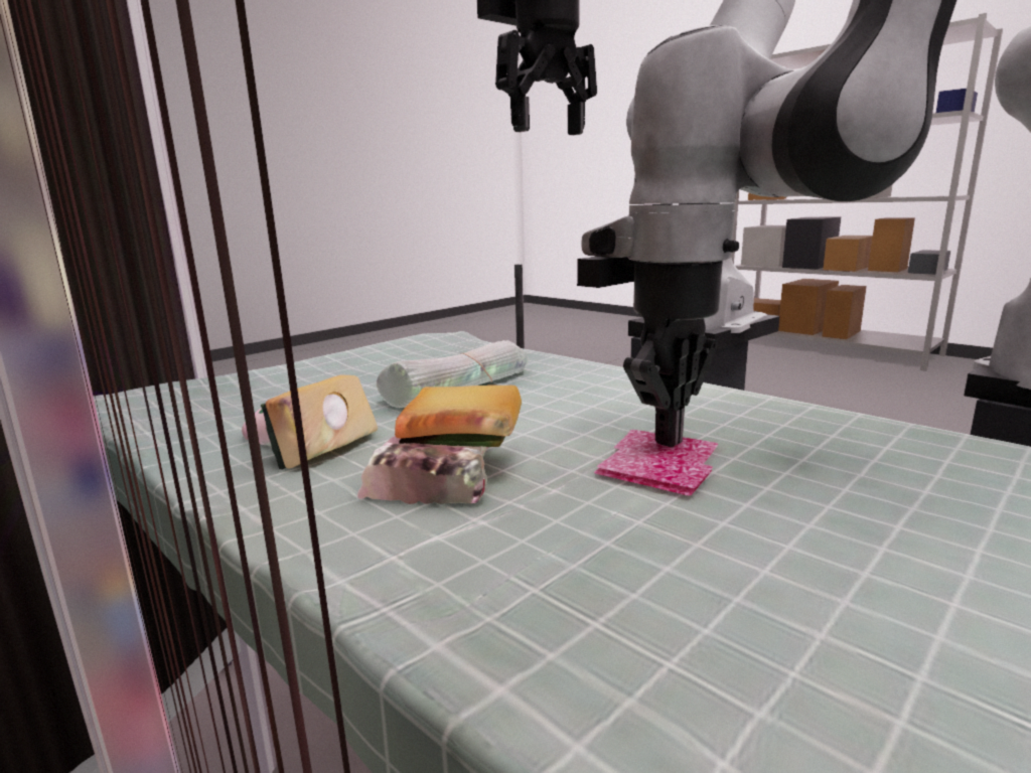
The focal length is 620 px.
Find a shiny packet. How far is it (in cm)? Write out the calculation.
Pixel: (416, 477)
Opposite edges: (366, 466), (487, 478)
Size in pixels = √((487 - 366)² + (478 - 466)²) = 122 px
Physical size ≈ 9.7 cm
Depth = focal length × physical size / size in pixels = 620 × 9.7 / 122 = 49.3 cm
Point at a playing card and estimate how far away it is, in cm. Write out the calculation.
Pixel: (647, 469)
Opposite edges: (607, 458), (703, 477)
Size in pixels = √((703 - 607)² + (477 - 458)²) = 98 px
Physical size ≈ 8.6 cm
Depth = focal length × physical size / size in pixels = 620 × 8.6 / 98 = 54.4 cm
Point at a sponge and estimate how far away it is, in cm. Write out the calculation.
Pixel: (358, 422)
Opposite edges: (318, 382), (343, 445)
Size in pixels = √((343 - 318)² + (445 - 382)²) = 68 px
Physical size ≈ 6.4 cm
Depth = focal length × physical size / size in pixels = 620 × 6.4 / 68 = 58.4 cm
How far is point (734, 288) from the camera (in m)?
1.010
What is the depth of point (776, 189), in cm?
50.1
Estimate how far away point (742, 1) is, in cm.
95.1
